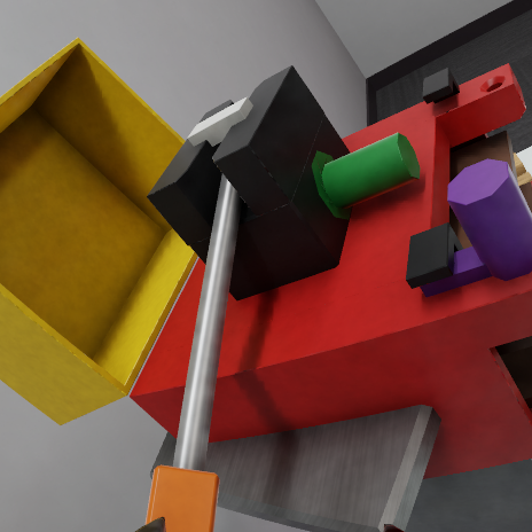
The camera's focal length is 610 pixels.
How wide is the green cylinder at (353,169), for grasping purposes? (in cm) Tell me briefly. Width-wise, the green cylinder at (353,169) comes in at 1.7 centimeters.
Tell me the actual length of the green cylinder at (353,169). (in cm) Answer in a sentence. At full length, the green cylinder at (353,169) measures close to 3.3 centimeters.
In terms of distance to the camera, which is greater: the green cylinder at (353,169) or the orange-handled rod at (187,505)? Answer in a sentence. Of the two, the green cylinder at (353,169) and the orange-handled rod at (187,505), the farther is the green cylinder.
